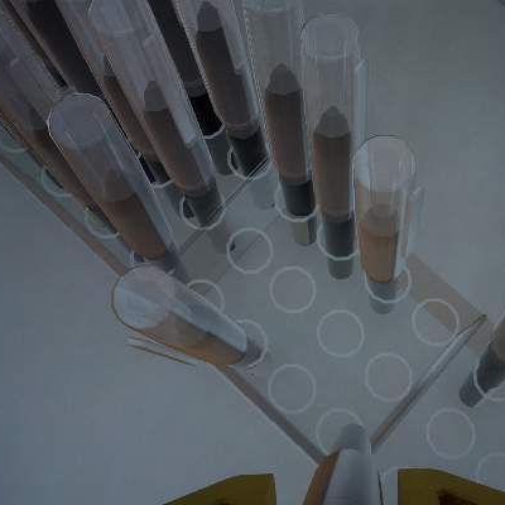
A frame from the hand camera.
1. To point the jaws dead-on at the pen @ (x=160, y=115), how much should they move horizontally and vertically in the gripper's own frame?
Left: 3.5 cm and up: 2.2 cm.
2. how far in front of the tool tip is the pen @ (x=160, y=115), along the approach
Approximately 8.3 cm.
